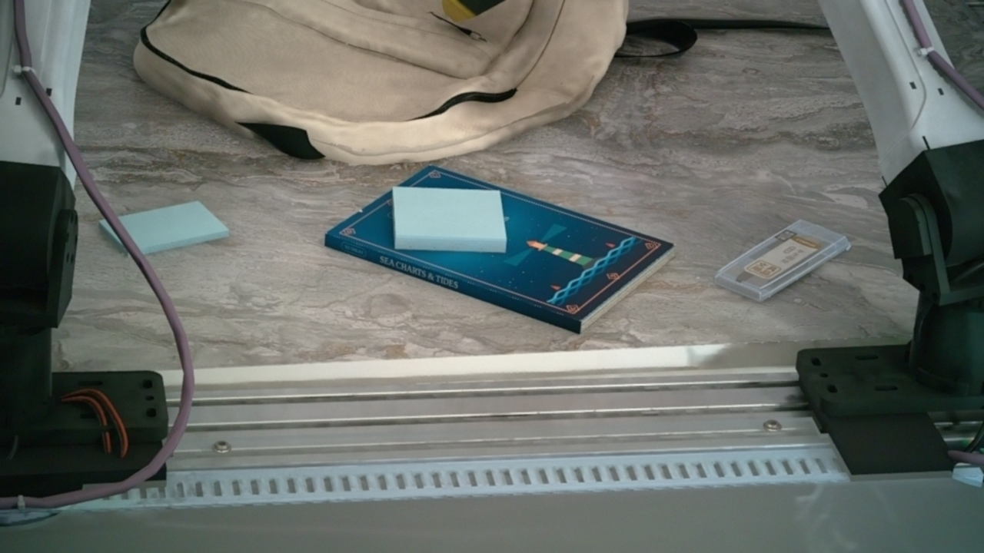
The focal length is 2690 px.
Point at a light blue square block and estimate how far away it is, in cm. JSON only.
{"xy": [427, 225], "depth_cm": 186.4}
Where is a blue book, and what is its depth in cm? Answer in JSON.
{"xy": [553, 265], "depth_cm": 184.8}
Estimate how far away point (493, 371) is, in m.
1.761
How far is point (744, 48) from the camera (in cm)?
223.3
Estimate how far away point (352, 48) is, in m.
2.136
